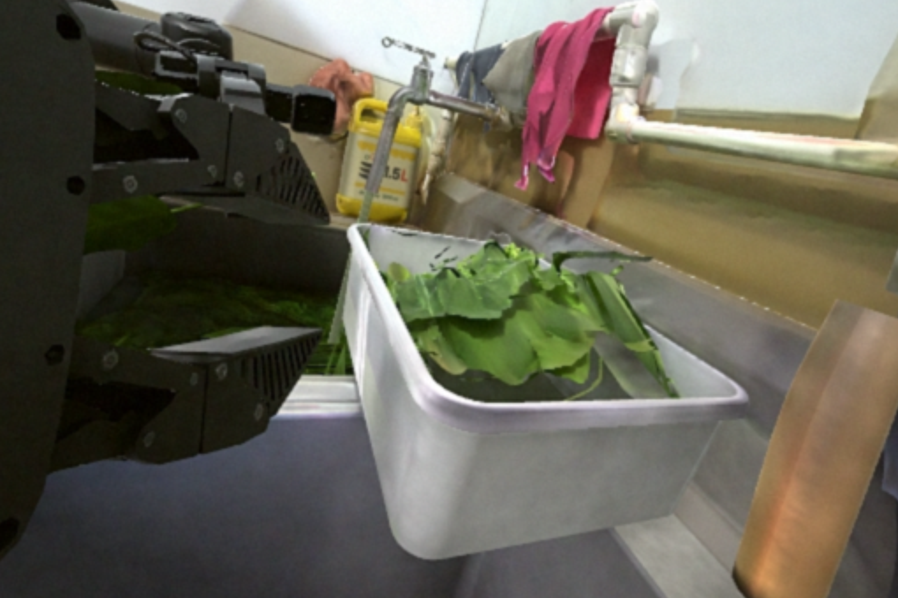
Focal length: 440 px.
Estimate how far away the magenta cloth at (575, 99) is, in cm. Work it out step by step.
Actual size ≈ 9.1 cm
Opposite edges: (530, 92), (607, 104)
Size in pixels = √((607 − 530)² + (104 − 92)²) = 78 px
Depth = focal length × actual size / size in pixels = 440 × 9.1 / 78 = 51.3 cm
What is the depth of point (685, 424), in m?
0.24
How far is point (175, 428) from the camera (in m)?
0.11
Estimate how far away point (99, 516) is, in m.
0.26
